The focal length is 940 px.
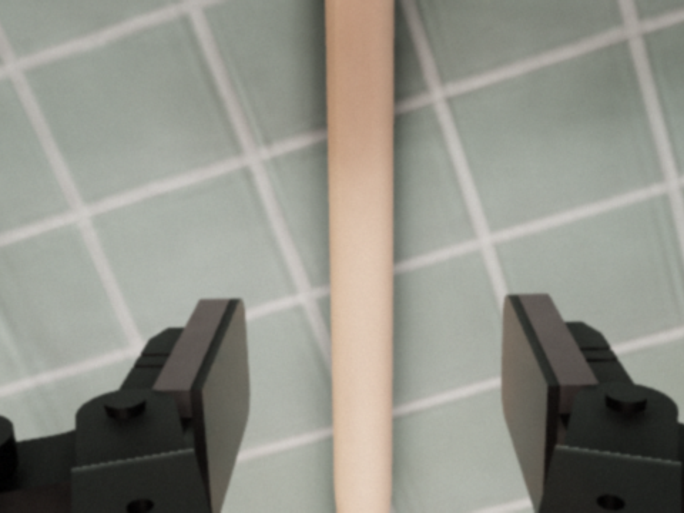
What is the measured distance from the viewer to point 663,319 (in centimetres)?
24.1

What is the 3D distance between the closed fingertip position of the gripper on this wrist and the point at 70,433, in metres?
0.053

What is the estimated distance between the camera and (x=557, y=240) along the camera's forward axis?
0.775ft

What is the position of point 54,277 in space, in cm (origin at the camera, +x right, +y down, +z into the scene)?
(-7.5, 0.5, 24.5)

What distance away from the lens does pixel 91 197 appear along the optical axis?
0.782ft

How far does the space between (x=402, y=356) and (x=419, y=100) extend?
0.068 m

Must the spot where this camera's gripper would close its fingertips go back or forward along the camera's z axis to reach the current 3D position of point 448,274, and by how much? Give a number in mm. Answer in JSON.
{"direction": "forward", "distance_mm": 85}

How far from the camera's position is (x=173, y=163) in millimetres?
234

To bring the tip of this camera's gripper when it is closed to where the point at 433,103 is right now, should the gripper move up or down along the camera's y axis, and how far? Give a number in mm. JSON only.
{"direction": "up", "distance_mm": 54}

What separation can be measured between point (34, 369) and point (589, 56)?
0.164 meters

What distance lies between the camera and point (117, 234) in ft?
0.790

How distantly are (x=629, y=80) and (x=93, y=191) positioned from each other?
0.439ft

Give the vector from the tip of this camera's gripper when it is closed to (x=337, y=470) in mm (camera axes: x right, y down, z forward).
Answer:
(-7, 39, 94)

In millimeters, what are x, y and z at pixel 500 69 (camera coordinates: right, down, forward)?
(38, -45, 224)

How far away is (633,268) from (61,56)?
15.0 cm

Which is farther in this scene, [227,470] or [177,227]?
[177,227]

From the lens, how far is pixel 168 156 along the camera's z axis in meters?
0.234

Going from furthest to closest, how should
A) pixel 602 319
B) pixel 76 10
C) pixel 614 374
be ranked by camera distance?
pixel 602 319 → pixel 76 10 → pixel 614 374

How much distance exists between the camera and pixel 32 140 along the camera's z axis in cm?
23.4

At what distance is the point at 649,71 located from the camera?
22.1cm

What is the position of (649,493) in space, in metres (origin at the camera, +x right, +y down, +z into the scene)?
(0.028, 0.022, 0.085)

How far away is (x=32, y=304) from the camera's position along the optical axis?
0.248 m

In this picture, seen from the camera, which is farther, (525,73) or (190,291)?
(190,291)

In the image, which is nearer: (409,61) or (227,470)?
(227,470)

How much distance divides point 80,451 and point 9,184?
14.9 cm

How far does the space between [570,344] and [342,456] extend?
124 mm

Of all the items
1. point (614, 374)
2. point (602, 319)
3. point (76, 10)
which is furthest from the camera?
point (602, 319)
